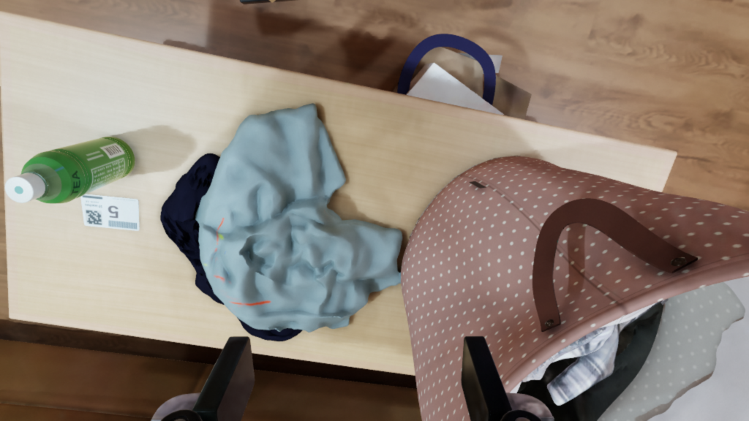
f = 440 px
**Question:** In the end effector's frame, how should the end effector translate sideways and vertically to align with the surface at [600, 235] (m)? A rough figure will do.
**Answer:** right: 0.22, down: 0.05

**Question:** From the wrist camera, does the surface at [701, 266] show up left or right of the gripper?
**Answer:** right

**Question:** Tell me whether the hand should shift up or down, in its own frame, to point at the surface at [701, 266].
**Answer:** down

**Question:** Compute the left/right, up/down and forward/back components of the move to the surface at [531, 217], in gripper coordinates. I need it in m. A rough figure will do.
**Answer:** right: 0.19, down: 0.07, forward: 0.33

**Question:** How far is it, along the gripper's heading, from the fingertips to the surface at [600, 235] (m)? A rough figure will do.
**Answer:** 0.24

